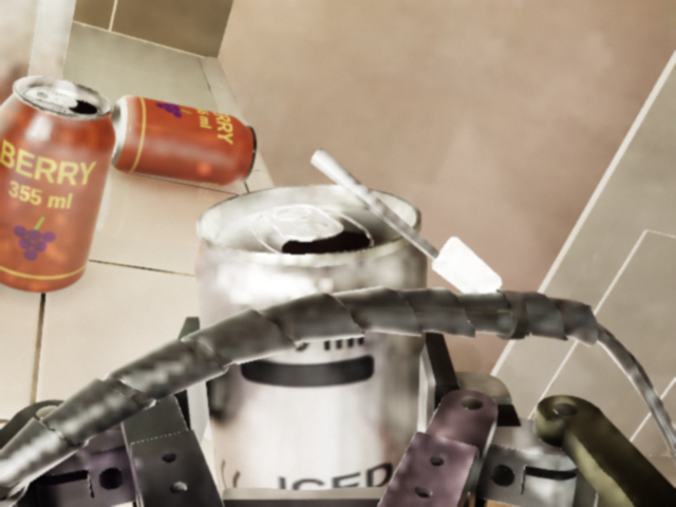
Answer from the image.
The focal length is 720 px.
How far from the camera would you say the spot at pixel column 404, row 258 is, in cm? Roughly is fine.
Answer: 16 cm
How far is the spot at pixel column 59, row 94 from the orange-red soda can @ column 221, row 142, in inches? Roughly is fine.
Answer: 9 in
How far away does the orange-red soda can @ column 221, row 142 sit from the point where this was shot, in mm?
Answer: 633 mm
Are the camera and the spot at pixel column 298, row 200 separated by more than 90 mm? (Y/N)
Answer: Y
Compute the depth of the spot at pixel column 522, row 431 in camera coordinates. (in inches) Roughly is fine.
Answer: 6 in
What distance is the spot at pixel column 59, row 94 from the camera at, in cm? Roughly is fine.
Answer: 43 cm
